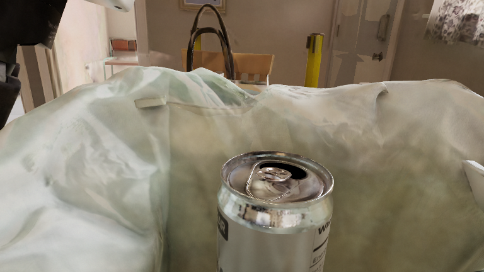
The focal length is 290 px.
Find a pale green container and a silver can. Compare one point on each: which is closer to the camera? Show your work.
Pale green container: pixel (147, 101), depth ≈ 19.6 cm
Silver can: pixel (273, 220), depth ≈ 11.8 cm
Comparison: 11.8 < 19.6
Closer to the camera: silver can
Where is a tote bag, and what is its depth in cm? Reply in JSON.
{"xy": [224, 42], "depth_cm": 101.7}
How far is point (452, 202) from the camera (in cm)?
17.0
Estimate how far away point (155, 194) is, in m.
0.185
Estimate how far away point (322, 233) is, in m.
0.129
